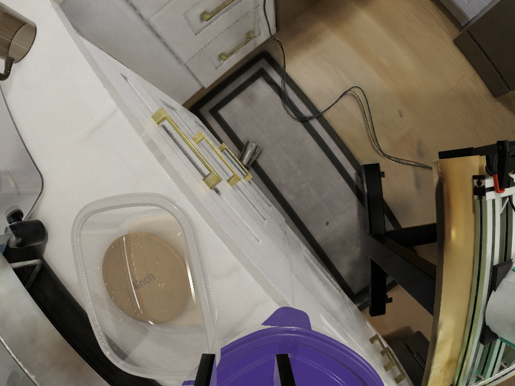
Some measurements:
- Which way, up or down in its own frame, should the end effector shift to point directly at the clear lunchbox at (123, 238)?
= up
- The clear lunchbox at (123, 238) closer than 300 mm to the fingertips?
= yes
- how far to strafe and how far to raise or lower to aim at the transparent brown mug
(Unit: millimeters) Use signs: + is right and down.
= -308, -299
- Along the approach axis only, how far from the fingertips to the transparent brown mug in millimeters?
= 101
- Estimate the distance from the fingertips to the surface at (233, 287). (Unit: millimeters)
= 124
